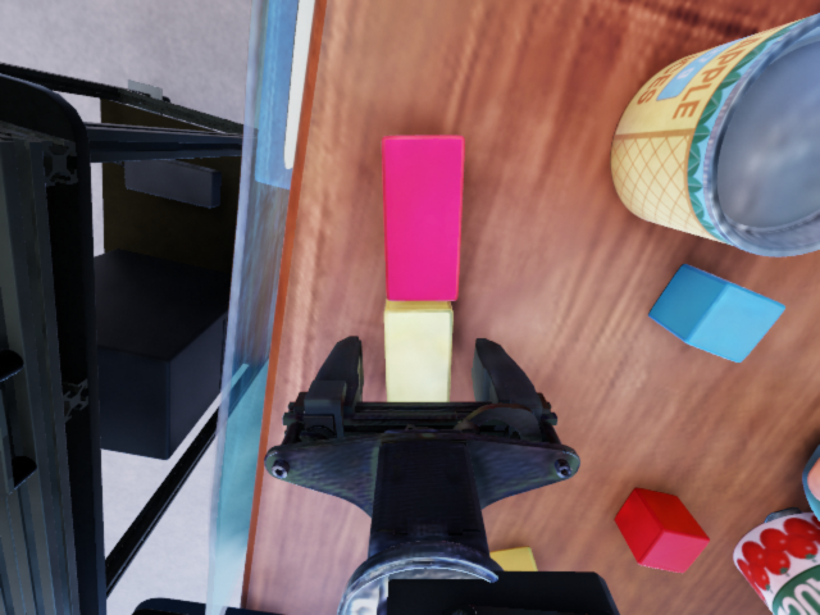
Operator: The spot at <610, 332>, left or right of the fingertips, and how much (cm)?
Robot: right 9.7 cm
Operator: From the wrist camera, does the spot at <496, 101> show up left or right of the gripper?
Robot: right
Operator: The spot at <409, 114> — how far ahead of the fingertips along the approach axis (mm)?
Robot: roughly 12 mm
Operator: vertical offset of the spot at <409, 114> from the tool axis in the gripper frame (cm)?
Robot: up 10.8 cm
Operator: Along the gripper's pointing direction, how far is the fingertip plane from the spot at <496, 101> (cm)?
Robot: roughly 1.2 cm
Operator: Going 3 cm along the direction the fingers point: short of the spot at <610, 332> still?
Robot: no
